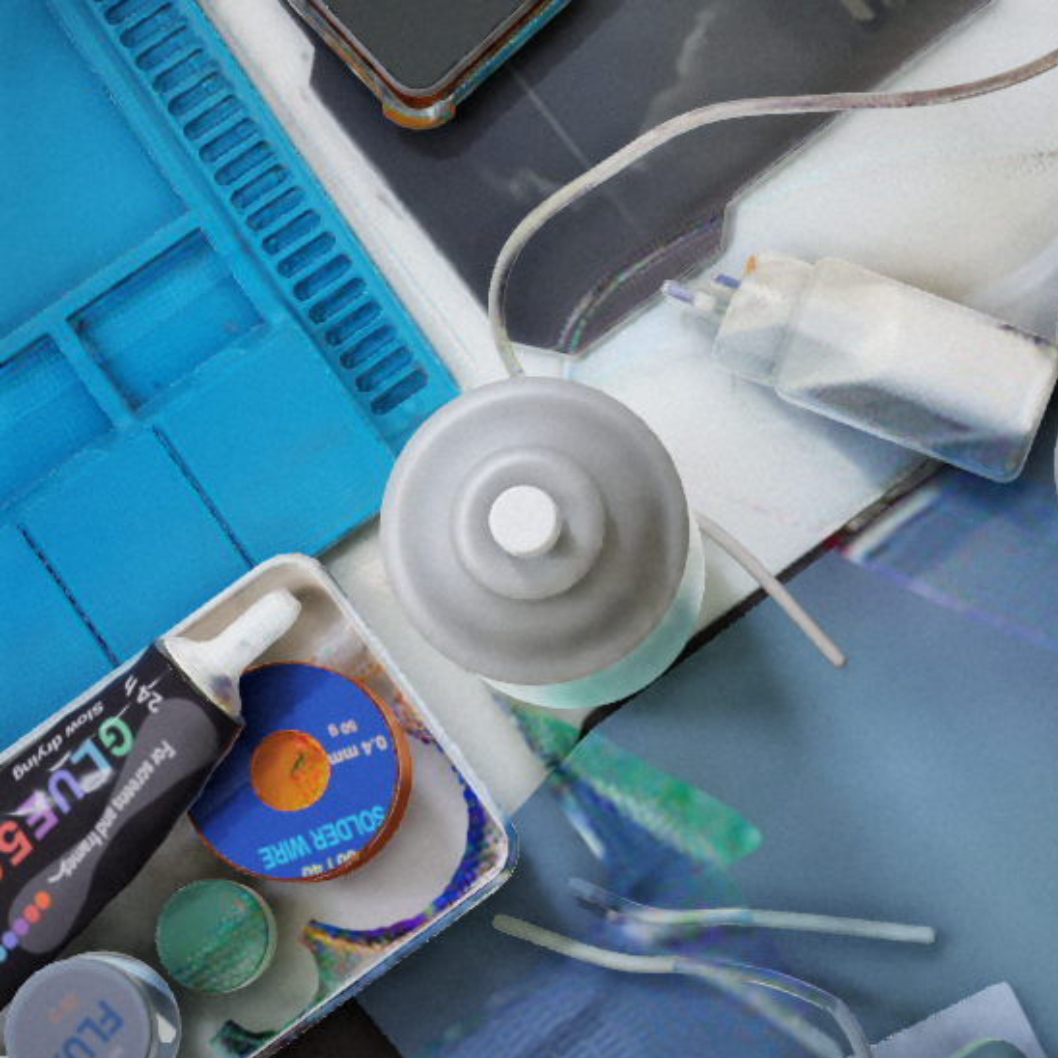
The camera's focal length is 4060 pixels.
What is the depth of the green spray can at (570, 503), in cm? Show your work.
True size ≈ 6.6 cm
Endpoints: (469, 671), (628, 407)
Size in pixels = √((628 − 469)² + (671 − 407)²) = 308 px
Distance = focal length × true size / size in pixels = 4060 × 6.6 / 308 = 87.0 cm
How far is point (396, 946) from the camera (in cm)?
101.9
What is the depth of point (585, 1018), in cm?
102.2
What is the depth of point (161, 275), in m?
1.036
